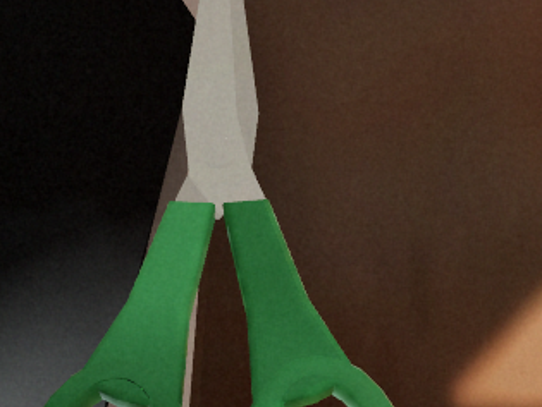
Of pixel 217,155 and pixel 57,174, the camera is closer to pixel 217,155.
The straight-line distance between pixel 221,139 and pixel 11,117 is 80.0 centimetres.
The actual distance between the green handled scissors at pixel 215,85 and pixel 217,155 is close to 1.6 centimetres.
From where the picture was taken, the green handled scissors at pixel 215,85 is about 15.1 centimetres away.
